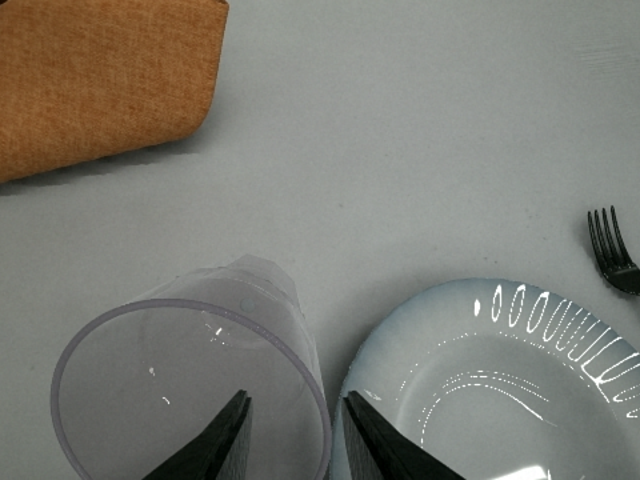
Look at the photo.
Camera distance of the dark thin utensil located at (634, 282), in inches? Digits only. 9.6
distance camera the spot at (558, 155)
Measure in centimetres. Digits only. 28.5
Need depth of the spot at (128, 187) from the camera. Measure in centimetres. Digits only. 20.7
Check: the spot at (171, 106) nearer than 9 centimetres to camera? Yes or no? no
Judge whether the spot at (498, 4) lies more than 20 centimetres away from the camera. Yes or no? yes
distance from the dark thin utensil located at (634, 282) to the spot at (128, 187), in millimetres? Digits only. 346
